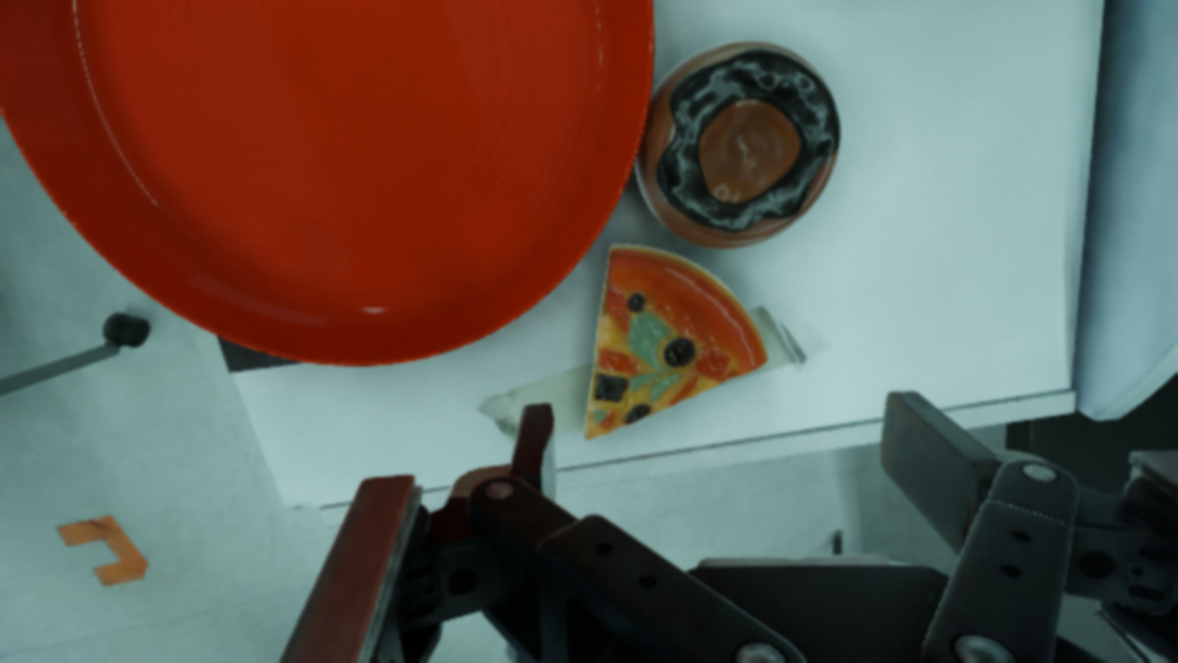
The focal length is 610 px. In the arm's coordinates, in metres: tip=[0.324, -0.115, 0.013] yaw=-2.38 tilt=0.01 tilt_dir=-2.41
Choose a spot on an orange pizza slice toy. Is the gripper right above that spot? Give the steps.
Orange pizza slice toy: pixel (669, 326)
Spot straight below the gripper: (688, 366)
Gap right in the picture ≈ -0.007 m
Gap up in the picture ≈ 0.013 m
Picture right, in the arm's axes = (cos(yaw), sin(yaw)) = (cos(-2.38), sin(-2.38)) = (-0.724, -0.690)
Picture up, in the arm's axes = (-sin(yaw), cos(yaw)) = (0.690, -0.724)
Move = gap right × picture right + gap up × picture up = -0.007 × (-0.724, -0.690) + 0.013 × (0.690, -0.724) = (0.014, -0.005) m
Target = tip + move = (0.324, -0.115) + (0.014, -0.005) = (0.338, -0.120) m
Distance to move = √(0.014² + (-0.005)²) = 0.015 m
Lined up (within 0.02 m)? 0.015 < 0.02, so yes
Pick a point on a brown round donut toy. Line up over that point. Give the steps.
Brown round donut toy: pixel (716, 157)
Spot straight below the gripper: (688, 366)
Gap right in the picture ≈ 0.006 m
Gap up in the picture ≈ 0.066 m
Picture right, in the arm's axes = (cos(yaw), sin(yaw)) = (cos(-2.38), sin(-2.38)) = (-0.724, -0.690)
Picture up, in the arm's axes = (-sin(yaw), cos(yaw)) = (0.690, -0.724)
Move = gap right × picture right + gap up × picture up = 0.006 × (-0.724, -0.690) + 0.066 × (0.690, -0.724) = (0.041, -0.052) m
Target = tip + move = (0.324, -0.115) + (0.041, -0.052) = (0.365, -0.167) m
Distance to move = √(0.041² + (-0.052)²) = 0.066 m
Lined up before the move (within 0.02 m)? 0.066 ≥ 0.02, so no
